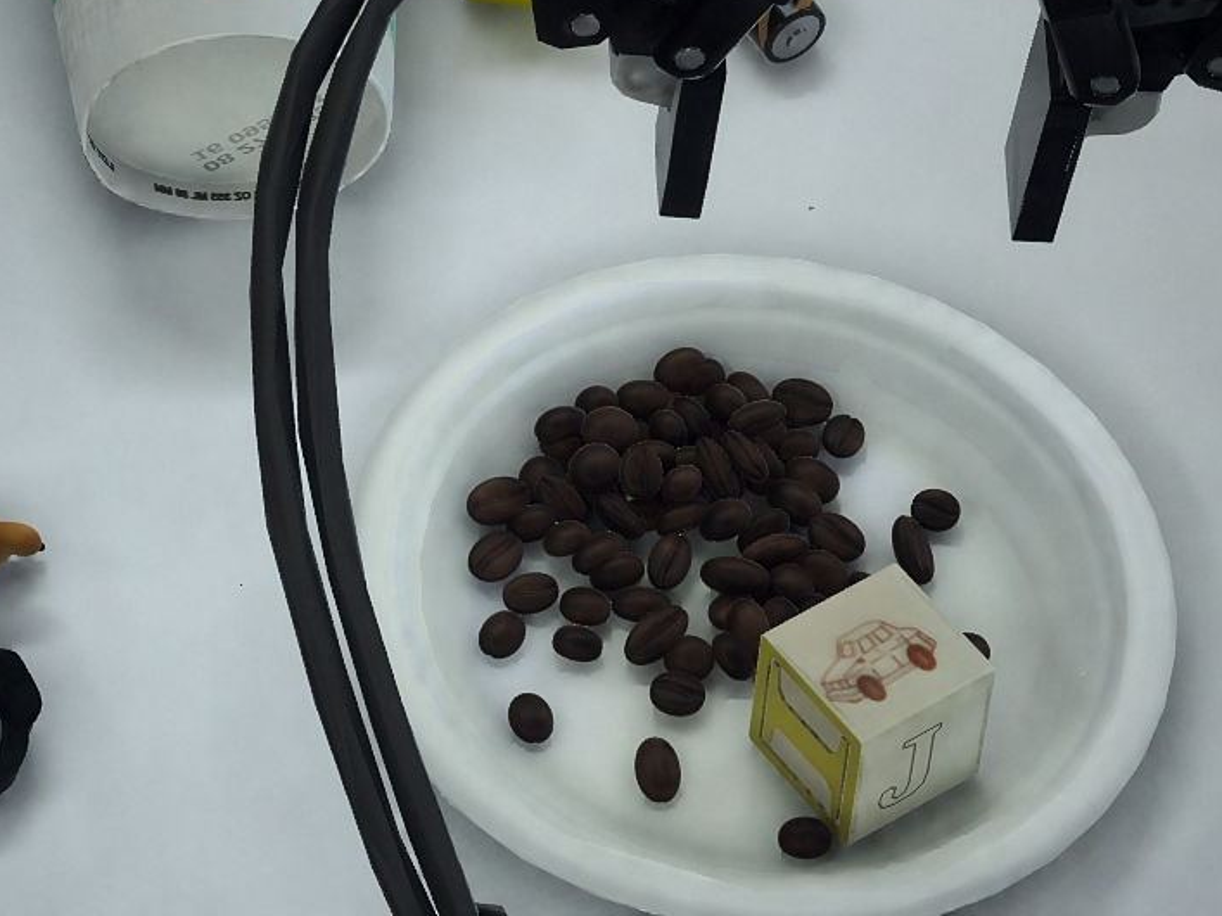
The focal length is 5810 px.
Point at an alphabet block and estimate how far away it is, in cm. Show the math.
Position in the image: (871, 659)
Edges: (817, 605), (927, 801)
Apparent size = √((927 - 817)² + (801 - 605)²) = 225 px
Actual size ≈ 4.2 cm
Depth = focal length × actual size / apparent size = 5810 × 4.2 / 225 = 108.5 cm
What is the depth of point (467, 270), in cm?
111.2
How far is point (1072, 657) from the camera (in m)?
1.056
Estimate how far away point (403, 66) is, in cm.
114.4
